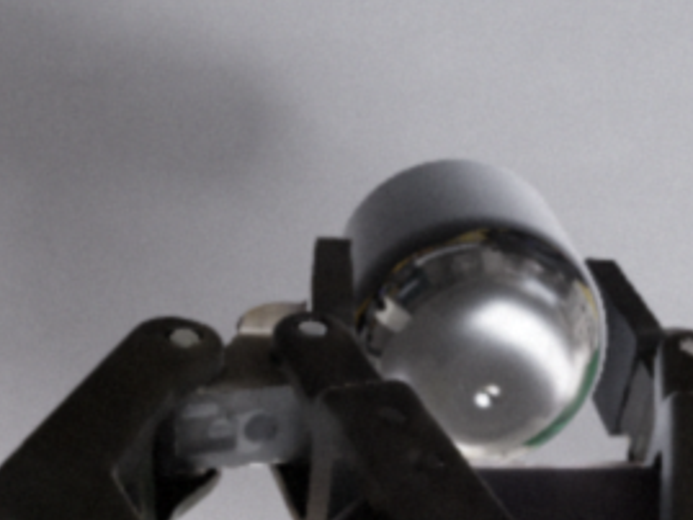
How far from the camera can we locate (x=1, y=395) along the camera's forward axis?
33.0cm

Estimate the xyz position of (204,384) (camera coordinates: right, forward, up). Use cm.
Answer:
(-2.0, 11.6, -1.8)

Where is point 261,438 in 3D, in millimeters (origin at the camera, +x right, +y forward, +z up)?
(-13, 123, -27)

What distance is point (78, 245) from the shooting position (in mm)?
303

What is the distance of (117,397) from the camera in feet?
0.333

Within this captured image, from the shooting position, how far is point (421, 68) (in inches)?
10.97

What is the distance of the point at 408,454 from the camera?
0.090 metres

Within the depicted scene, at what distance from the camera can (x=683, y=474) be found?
89 mm

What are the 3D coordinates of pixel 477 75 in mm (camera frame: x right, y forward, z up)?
(46, 280, 65)

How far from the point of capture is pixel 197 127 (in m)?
0.285

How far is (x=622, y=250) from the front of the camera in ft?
1.017

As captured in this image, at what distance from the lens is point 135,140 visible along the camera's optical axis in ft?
0.939
